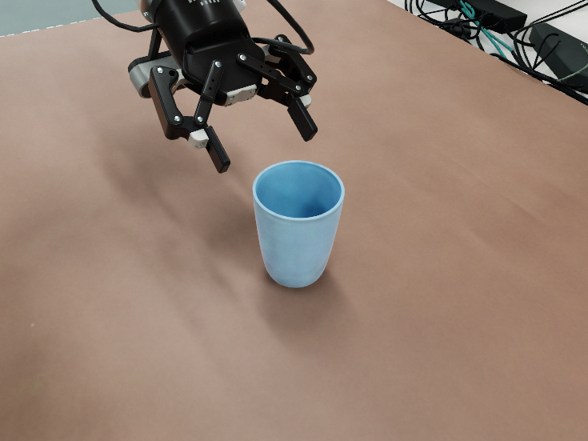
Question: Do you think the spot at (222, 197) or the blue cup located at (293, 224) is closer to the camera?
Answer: the blue cup located at (293, 224)

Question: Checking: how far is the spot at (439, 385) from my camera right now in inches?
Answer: 17 inches

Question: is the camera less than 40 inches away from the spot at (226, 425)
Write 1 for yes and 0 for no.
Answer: 1

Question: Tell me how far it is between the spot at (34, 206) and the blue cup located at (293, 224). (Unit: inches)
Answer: 13 inches

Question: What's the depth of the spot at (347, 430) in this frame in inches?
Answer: 16 inches

